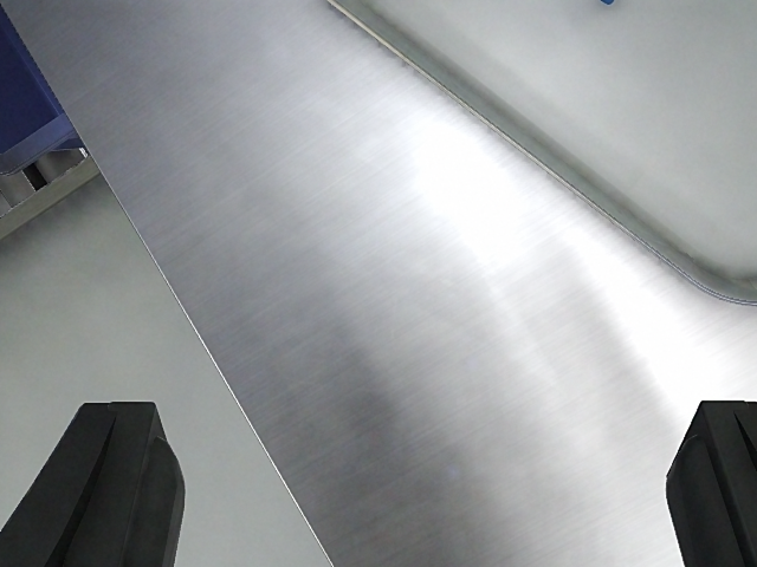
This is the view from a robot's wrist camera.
To be level with point <243, 295>, the gripper must still advance 15 cm.
The forward distance from the fingertips along the gripper's axis to point <289, 360> is 13 cm.
Right now, point <697, 2> is 23 cm from the gripper tips.
Relative to the end effector, point <289, 360> falls on the left.
Relative to the end effector, point <243, 295> falls on the left.
